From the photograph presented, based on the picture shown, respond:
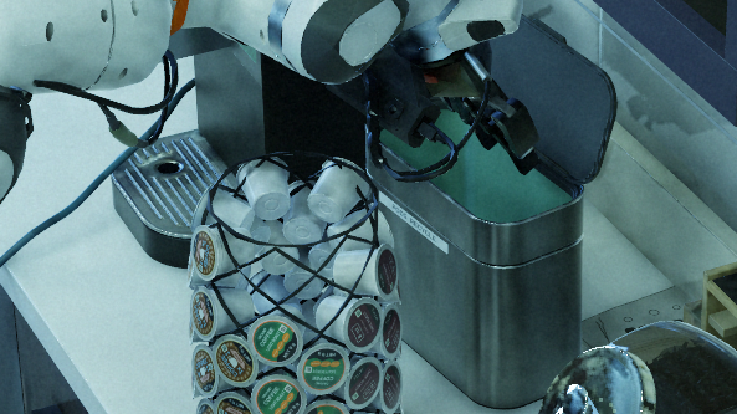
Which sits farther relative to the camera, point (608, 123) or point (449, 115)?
point (449, 115)

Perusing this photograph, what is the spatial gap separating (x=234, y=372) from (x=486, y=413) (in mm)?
293

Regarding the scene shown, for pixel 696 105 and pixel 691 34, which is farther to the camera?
pixel 696 105

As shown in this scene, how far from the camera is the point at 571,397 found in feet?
8.709

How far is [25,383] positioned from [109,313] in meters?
0.213

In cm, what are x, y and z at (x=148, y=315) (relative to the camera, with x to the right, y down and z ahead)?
(-22.2, 10.9, 308.7)

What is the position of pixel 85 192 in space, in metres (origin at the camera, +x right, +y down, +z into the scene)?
(-0.297, -0.016, 3.206)

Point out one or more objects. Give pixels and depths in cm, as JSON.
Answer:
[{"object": "coffee pod", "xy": [238, 412], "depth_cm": 279.0}]

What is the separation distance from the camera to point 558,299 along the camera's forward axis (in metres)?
2.900

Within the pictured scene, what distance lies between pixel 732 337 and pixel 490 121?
301 millimetres

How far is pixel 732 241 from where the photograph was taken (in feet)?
9.809

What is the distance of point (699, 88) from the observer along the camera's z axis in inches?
88.47

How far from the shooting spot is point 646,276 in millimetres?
3125

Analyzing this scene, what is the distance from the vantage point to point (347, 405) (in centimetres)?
283.1

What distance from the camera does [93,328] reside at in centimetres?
307.0

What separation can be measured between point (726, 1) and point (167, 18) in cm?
49.0

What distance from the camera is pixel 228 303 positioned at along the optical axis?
276.5 cm

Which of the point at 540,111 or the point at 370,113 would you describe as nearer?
the point at 370,113
